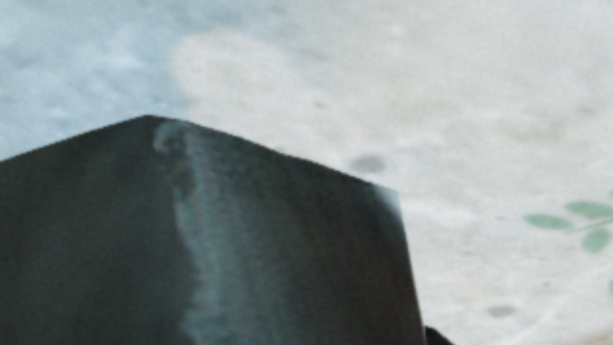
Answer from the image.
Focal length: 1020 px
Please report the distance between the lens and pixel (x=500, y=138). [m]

0.22 meters, roughly.

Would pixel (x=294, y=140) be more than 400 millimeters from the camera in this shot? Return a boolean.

false

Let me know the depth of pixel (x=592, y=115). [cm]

Approximately 21 centimeters.

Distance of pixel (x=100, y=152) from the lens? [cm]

Looks like 10 centimeters.

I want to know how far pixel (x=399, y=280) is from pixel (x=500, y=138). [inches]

About 5 inches apart.

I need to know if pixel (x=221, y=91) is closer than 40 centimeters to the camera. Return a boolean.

true

